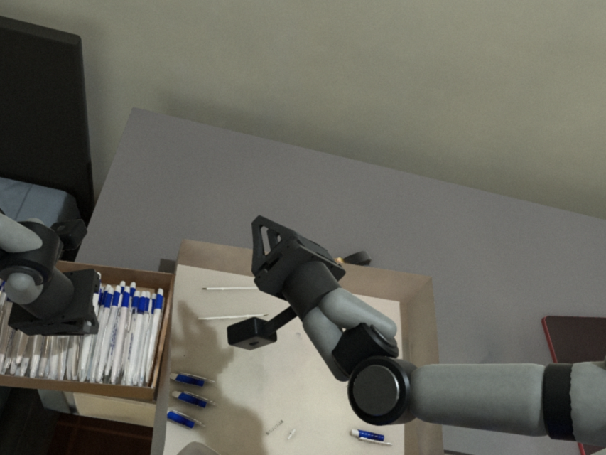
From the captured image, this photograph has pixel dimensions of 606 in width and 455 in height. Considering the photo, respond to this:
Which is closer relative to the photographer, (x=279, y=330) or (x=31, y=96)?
(x=279, y=330)

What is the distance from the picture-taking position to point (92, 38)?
1.135m

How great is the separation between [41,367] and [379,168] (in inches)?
26.79

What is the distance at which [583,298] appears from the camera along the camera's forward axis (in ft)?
3.742

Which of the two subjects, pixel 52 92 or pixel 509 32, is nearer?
pixel 509 32

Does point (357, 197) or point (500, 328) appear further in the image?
point (357, 197)

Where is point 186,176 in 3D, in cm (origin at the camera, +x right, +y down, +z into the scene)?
(-20.0, -8.8, 109.6)

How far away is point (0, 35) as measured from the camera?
1.043 meters

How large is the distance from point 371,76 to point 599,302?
0.592 meters

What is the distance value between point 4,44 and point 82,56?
4.73 inches

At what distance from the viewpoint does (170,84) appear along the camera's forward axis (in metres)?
1.213

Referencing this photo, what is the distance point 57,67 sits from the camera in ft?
3.560

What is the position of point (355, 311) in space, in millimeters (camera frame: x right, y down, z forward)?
(54, 86, 646)

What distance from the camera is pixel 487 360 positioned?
1024 mm

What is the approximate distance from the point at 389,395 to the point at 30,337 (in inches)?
20.39

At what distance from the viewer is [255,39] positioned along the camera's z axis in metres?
1.110

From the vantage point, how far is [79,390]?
84.7 cm
